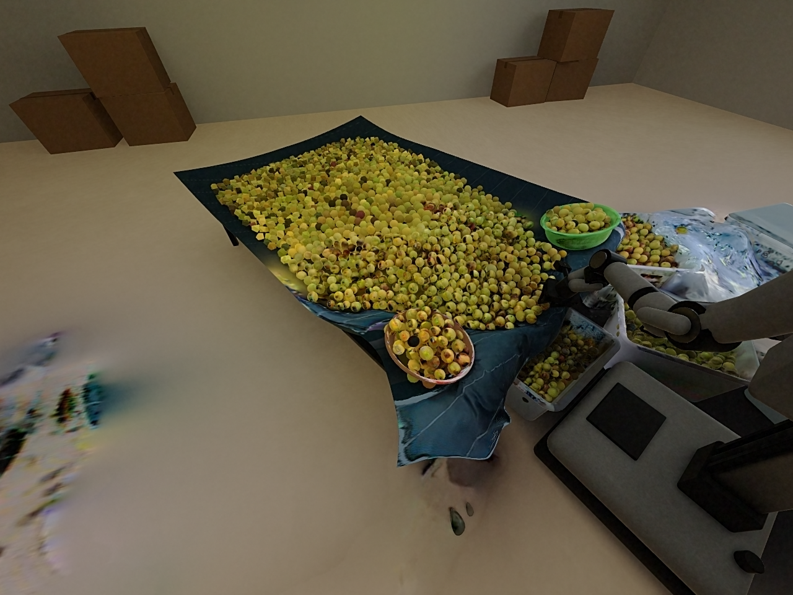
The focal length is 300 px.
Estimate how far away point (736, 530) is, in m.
0.712
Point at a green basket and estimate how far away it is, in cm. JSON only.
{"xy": [585, 240], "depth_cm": 111.6}
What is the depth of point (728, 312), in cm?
45.3
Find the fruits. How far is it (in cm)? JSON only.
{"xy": [436, 341], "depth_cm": 73.3}
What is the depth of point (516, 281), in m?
1.096
